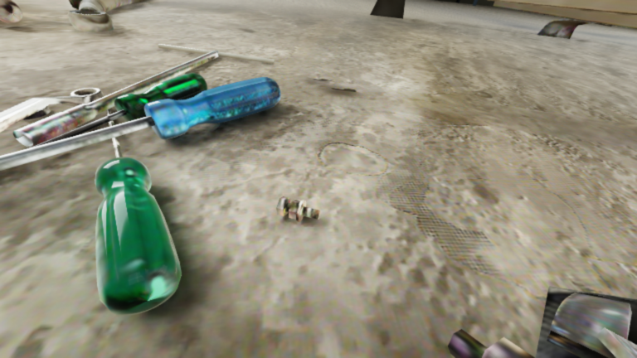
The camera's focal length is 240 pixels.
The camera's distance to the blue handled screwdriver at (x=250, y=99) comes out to 23.3 cm.
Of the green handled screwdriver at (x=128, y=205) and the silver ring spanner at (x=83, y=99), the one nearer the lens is the green handled screwdriver.
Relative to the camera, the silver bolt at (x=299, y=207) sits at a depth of 14.1 cm.
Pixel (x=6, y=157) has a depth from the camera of 14.0 cm.
